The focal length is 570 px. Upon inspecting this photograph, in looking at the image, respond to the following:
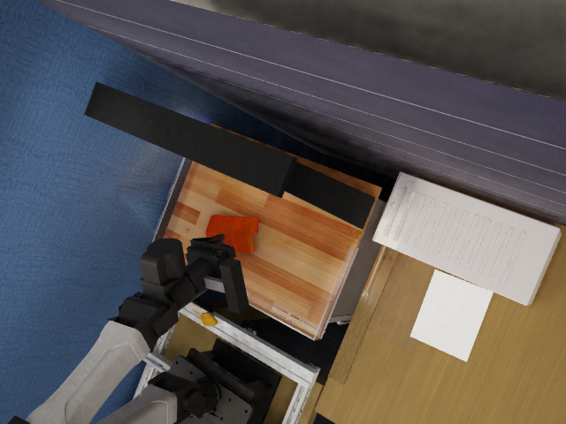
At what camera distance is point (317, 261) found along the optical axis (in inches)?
41.77

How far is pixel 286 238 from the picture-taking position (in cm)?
109.7

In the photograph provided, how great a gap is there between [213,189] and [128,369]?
448 mm

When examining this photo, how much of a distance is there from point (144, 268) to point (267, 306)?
291mm

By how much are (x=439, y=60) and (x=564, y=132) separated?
1.606ft

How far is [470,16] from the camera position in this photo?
0.646 meters

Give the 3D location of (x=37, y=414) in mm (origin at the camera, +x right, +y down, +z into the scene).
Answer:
(-330, 273, 763)

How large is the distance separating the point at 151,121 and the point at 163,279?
251 mm

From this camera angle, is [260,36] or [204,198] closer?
[260,36]

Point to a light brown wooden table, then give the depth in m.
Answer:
[387, 254], 1.145 m

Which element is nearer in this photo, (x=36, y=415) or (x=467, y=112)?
(x=467, y=112)

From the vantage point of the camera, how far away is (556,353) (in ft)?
3.263

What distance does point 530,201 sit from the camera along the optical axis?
2.896 feet

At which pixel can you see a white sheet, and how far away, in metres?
[446,302], 1.087 metres

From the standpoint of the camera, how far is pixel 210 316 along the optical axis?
4.093ft

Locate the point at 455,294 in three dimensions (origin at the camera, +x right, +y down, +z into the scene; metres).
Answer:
(0.329, 0.157, 1.080)

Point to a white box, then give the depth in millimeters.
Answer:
[451, 244], 978 millimeters

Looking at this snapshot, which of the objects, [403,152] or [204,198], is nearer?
[403,152]

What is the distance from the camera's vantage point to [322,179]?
0.811m

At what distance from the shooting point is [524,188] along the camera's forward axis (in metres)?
0.759
